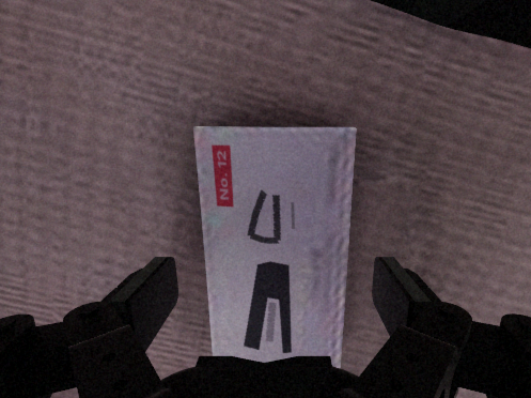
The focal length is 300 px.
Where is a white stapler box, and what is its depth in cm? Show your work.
Location: (266, 265)
Edges: (204, 246), (348, 247)
Apparent size = √((348 - 204)² + (247 - 246)²) = 144 px
True size ≈ 6.2 cm
Depth = focal length × true size / apparent size = 300 × 6.2 / 144 = 12.9 cm
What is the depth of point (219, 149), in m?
0.12
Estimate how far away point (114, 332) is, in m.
0.07
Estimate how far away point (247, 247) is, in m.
0.13
